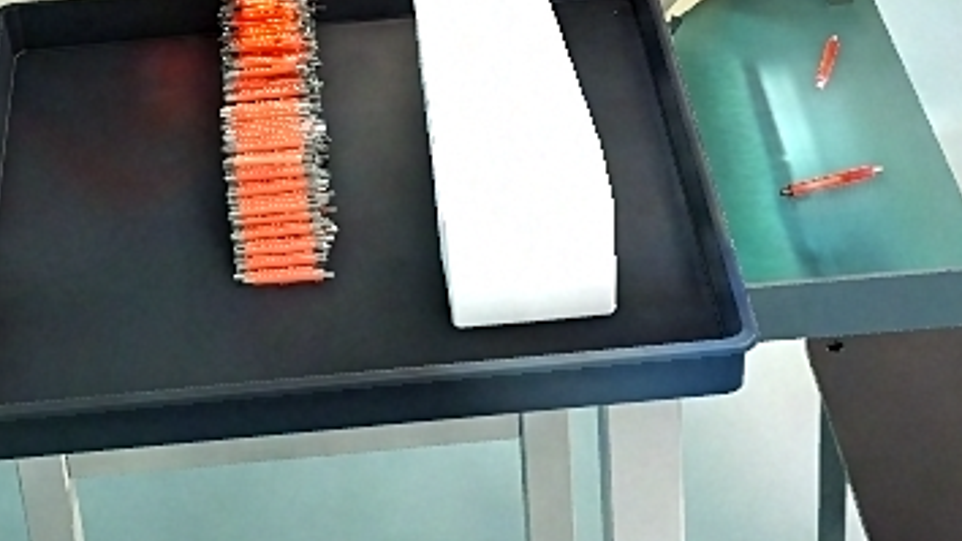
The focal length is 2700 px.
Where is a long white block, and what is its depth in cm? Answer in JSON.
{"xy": [517, 172], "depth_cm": 117.6}
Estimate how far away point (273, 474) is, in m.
2.324
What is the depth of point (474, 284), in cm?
116.3
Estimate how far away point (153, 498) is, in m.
2.308
